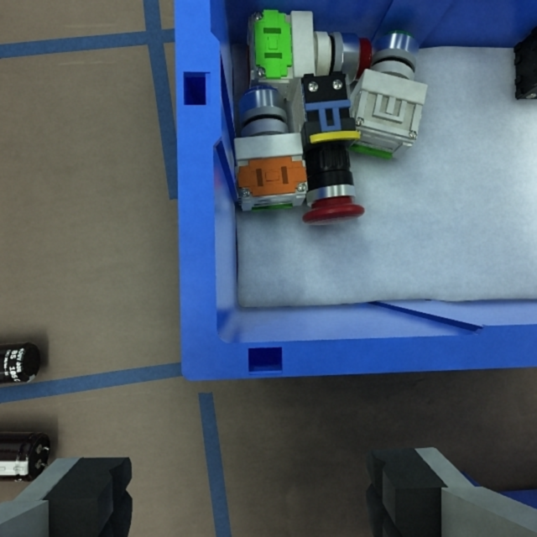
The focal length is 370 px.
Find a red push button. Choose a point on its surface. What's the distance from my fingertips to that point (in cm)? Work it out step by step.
Where the fingertips would meet: pixel (250, 481), depth: about 8.3 cm
Red push button: pixel (319, 95), depth: about 20.2 cm
Ahead = object depth - fingertip depth = 20.2 - 8.3 = 11.9 cm
Right of the fingertips: about 3.2 cm
Down from the fingertips: about -14.3 cm
Distance = sqrt(ahead^2 + right^2 + down^2) = sqrt(11.9^2 + 3.2^2 + (-14.3)^2) = 18.9 cm
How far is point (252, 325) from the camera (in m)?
0.16
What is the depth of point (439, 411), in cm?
27.5
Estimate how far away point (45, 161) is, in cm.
26.2
